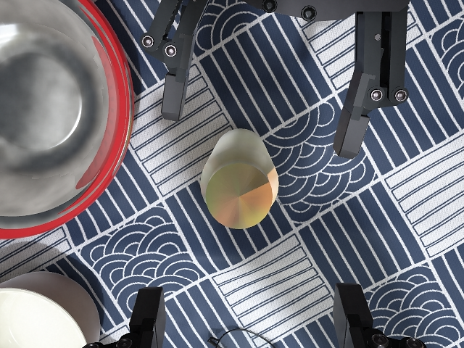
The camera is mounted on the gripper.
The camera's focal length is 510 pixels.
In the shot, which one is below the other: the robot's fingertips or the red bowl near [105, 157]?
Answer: The robot's fingertips.
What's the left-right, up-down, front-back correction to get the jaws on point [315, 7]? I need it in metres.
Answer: 0.03 m to the right, then 0.09 m up, then 0.07 m forward.
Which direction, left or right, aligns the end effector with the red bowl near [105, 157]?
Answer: Left.
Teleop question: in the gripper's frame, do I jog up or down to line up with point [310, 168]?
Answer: Down.
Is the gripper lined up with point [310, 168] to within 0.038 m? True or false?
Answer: False.
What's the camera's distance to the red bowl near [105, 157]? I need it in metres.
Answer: About 0.34 m.
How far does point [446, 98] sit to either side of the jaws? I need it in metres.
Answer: 0.15 m to the right.
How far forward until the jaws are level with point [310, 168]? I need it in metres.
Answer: About 0.21 m.
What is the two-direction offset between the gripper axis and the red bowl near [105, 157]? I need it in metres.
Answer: 0.09 m to the left, then 0.03 m down.
